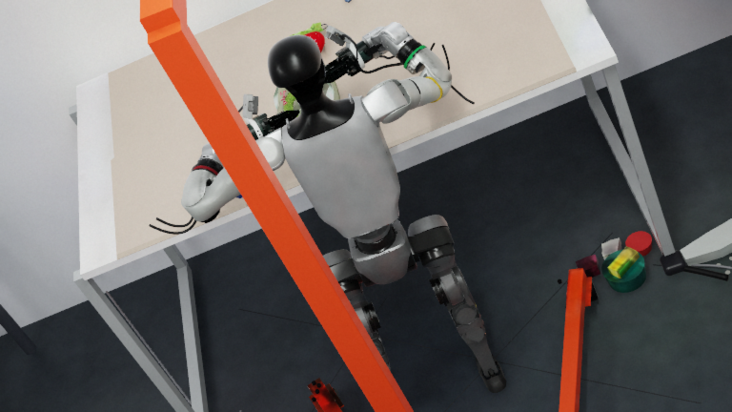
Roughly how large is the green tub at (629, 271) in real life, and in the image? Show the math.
Physical size: about 12.2 cm
Opposite edges: (615, 250), (635, 289)
Apparent size = sqrt((635 - 615)^2 + (289 - 250)^2) = 44 px
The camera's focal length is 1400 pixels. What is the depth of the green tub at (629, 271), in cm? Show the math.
Distance = focal length * physical size / apparent size = 1400 * 12.2 / 44 = 388.2 cm
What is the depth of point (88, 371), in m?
4.29
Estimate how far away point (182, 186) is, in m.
3.47
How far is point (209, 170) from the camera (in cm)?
307.2
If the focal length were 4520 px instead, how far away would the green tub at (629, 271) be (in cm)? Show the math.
Distance = focal length * physical size / apparent size = 4520 * 12.2 / 44 = 1253.3 cm
